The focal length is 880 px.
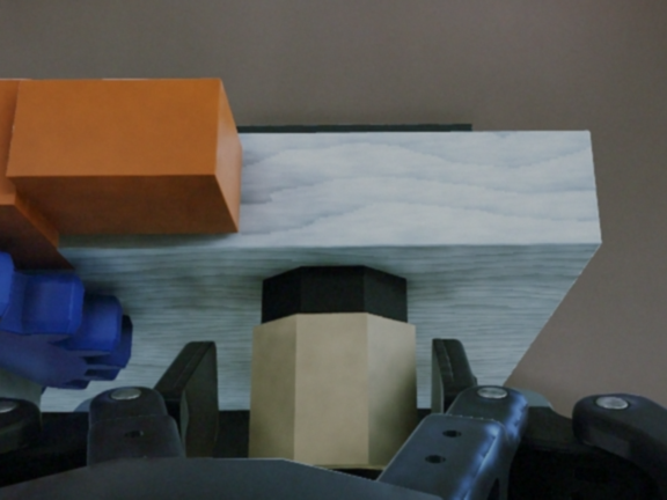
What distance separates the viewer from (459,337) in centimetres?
22.9

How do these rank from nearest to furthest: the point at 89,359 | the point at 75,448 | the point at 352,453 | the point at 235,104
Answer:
the point at 75,448 → the point at 352,453 → the point at 89,359 → the point at 235,104

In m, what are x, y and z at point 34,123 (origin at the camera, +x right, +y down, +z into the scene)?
(-0.049, -0.021, 0.147)

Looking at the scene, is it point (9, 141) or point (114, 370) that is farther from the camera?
point (114, 370)

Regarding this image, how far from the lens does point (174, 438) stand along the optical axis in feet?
0.381

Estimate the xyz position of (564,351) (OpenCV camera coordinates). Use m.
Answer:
(0.094, 0.041, 0.355)

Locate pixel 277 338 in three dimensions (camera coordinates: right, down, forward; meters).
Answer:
(-0.011, 0.017, 0.173)

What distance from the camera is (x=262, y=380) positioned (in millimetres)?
174

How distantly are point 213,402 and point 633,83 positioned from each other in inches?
11.24

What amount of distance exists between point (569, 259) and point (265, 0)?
0.286m

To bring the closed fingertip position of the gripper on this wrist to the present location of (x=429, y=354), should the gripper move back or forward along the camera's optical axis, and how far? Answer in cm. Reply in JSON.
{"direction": "forward", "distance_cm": 5.4}

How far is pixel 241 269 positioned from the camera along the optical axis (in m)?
0.177

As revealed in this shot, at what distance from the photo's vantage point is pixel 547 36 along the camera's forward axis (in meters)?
0.406

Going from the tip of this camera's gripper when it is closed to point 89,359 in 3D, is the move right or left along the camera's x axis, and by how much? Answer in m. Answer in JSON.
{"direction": "left", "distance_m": 0.052}

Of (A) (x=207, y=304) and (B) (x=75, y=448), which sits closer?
(B) (x=75, y=448)

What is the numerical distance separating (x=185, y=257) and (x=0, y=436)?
5.1 cm

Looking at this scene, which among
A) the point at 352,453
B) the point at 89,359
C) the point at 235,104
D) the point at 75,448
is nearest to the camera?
the point at 75,448

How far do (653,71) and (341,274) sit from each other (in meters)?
0.280

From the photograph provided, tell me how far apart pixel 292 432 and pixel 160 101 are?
0.064m

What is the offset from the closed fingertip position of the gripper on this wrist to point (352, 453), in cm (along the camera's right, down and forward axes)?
(0.5, 0.8, -3.2)

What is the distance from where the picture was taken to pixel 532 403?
0.498 ft

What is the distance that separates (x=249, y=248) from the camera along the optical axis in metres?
0.166

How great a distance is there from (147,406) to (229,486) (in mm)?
90

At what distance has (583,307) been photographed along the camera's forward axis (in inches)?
14.20

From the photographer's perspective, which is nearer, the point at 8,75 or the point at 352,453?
the point at 352,453

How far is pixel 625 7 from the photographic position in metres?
0.410

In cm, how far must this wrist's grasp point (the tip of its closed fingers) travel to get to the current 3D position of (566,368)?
18.7
